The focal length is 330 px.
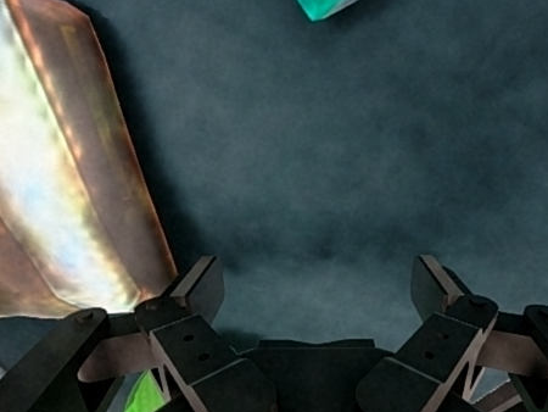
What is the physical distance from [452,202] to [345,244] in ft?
0.167

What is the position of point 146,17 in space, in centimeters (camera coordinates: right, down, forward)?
(-3.7, -5.6, 11.8)

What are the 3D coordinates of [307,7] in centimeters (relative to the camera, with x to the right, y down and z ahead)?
(1.1, -5.1, 9.6)

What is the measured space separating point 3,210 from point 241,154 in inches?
3.22

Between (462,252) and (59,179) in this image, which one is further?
(462,252)

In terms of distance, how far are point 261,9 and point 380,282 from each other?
0.125m

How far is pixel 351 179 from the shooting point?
0.444 ft

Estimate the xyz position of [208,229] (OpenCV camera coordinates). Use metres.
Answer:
(-0.027, 0.013, 0.156)

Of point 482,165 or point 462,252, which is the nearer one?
point 482,165

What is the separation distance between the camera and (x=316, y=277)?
0.163m

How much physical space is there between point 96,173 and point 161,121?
0.098ft

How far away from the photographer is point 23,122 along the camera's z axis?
11.4 centimetres

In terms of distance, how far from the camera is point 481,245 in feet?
0.469

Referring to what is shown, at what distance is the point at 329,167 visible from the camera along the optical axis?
0.134 metres

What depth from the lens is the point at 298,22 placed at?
11.3cm

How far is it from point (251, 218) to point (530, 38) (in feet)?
0.393

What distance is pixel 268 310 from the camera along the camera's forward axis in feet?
0.587

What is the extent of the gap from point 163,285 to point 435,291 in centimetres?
11.0

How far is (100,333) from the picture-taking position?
0.097 meters

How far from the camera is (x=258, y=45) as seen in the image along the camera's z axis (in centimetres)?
11.7
